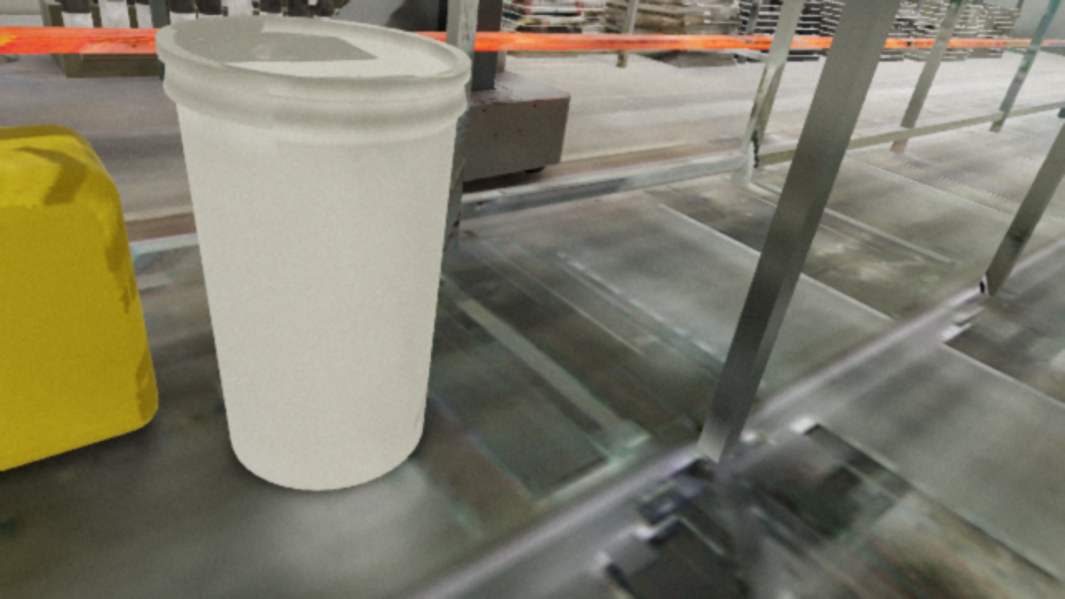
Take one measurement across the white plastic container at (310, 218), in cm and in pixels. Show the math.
True size ≈ 58.2 cm
Edge pixels: (270, 482), (316, 18)
Size in pixels = √((316 − 270)² + (482 − 18)²) = 466 px
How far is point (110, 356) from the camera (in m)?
0.824
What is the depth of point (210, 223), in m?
0.707
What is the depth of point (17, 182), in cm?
70.6
